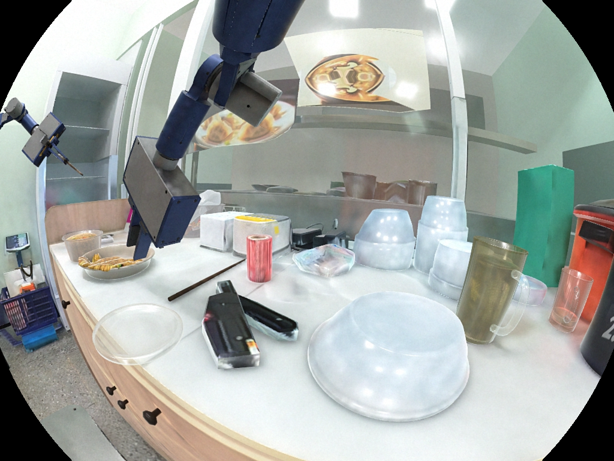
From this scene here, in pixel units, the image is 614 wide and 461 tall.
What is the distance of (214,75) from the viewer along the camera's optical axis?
0.629 feet

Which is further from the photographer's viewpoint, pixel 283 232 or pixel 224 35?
pixel 283 232

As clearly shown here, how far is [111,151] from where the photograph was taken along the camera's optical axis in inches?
43.75

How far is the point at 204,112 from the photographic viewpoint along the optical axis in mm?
225

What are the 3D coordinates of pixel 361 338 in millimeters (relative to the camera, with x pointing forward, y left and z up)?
(185, -49, -97)

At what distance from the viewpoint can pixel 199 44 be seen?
0.798 m

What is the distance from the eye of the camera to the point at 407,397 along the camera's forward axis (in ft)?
0.458

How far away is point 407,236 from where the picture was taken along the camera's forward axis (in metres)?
0.522

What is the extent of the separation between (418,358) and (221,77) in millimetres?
311

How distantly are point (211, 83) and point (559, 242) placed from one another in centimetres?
83.1

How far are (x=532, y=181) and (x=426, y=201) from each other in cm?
35.7

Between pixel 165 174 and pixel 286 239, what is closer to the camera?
pixel 165 174

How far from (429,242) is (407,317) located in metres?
0.344

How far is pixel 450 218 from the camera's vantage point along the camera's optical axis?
466 mm

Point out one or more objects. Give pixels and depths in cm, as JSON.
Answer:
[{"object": "shallow bowl", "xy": [118, 274], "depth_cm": 32.4}, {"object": "translucent plastic bowl", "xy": [427, 368], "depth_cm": 14.7}, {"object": "clear round plastic lid", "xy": [129, 331], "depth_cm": 20.2}]

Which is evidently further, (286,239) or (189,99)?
(286,239)

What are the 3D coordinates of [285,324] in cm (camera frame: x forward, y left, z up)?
(25.6, 2.6, -11.3)

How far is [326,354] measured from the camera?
0.200 m
